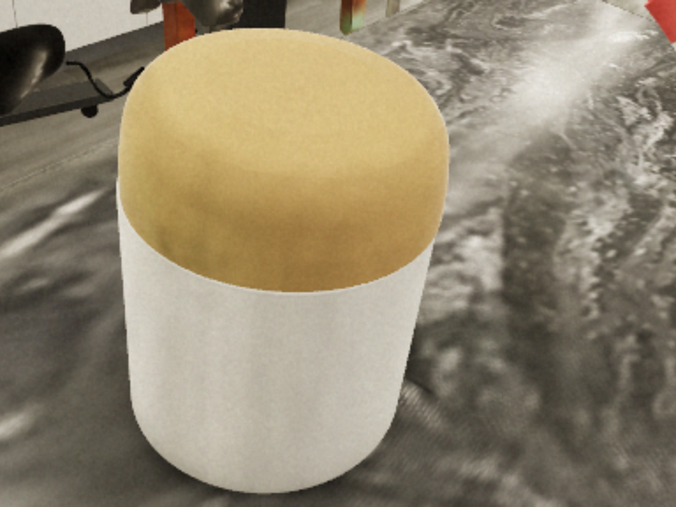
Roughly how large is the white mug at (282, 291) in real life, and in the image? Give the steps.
True size: about 13.2 cm
Edge pixels: (282, 30), (282, 492)
Apparent size = 492 - 30 = 462 px
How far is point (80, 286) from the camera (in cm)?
28.3
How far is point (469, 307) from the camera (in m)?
0.32
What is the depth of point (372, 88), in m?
0.20
